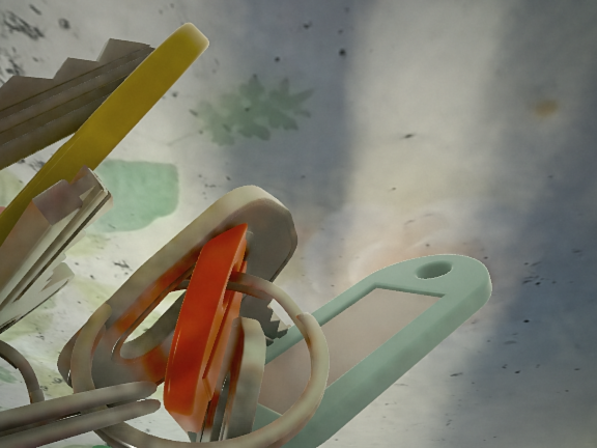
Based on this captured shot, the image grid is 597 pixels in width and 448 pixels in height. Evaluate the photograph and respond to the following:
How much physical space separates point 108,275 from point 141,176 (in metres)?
0.063

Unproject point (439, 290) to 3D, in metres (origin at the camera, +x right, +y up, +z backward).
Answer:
(0.020, -0.009, -0.078)

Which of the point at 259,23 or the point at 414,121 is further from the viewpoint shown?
the point at 414,121

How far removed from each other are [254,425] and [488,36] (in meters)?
0.118

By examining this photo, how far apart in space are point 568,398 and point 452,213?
180mm

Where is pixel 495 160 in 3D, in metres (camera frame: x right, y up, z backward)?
(0.062, 0.020, -0.172)

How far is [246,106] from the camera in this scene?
159 millimetres

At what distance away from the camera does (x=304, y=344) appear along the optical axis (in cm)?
7.7

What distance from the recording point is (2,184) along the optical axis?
7.34 inches

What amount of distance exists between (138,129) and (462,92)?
95 mm

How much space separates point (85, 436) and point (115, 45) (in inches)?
14.76

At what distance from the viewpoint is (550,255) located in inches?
8.18

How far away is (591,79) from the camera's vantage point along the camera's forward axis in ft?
0.488

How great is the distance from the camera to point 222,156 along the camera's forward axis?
0.570ft

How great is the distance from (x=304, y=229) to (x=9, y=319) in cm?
14.1

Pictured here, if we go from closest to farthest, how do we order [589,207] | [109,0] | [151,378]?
1. [151,378]
2. [109,0]
3. [589,207]

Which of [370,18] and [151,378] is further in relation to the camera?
[370,18]

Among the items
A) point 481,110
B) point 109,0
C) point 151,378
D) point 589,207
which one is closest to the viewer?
point 151,378

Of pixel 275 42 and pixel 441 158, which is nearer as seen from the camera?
pixel 275 42

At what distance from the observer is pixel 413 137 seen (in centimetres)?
16.6

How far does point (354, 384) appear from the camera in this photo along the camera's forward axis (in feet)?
0.204

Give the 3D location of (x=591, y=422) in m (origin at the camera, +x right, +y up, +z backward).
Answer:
(0.176, -0.119, -0.331)

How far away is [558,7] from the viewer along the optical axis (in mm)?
134
